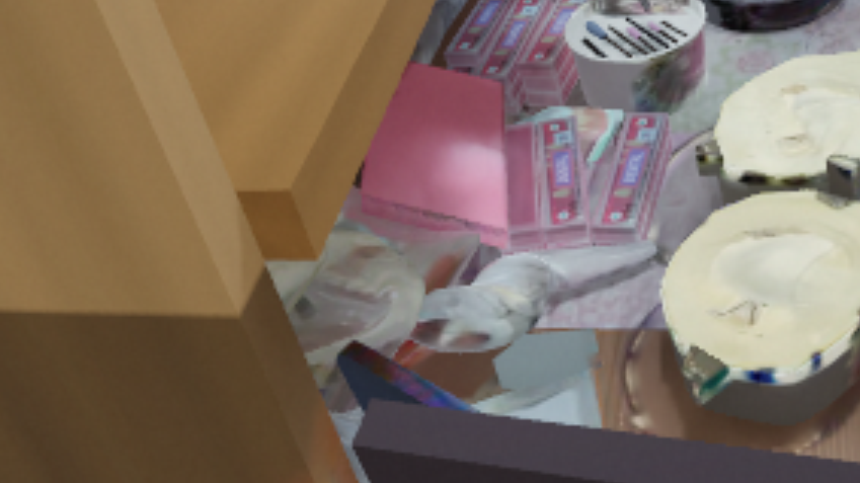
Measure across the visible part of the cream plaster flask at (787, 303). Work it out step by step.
Real size ≈ 10.1 cm
Edges: (738, 201), (835, 400)
Apparent size = √((835 − 738)² + (400 − 201)²) = 221 px
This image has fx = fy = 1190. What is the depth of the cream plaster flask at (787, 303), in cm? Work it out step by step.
Distance = focal length × real size ÷ apparent size = 1190 × 10.1 ÷ 221 = 54.4 cm
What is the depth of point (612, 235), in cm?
58.5
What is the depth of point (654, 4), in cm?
70.6
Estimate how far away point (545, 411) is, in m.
0.523
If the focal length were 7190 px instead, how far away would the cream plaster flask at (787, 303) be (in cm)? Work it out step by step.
Distance = focal length × real size ÷ apparent size = 7190 × 10.1 ÷ 221 = 328.6 cm
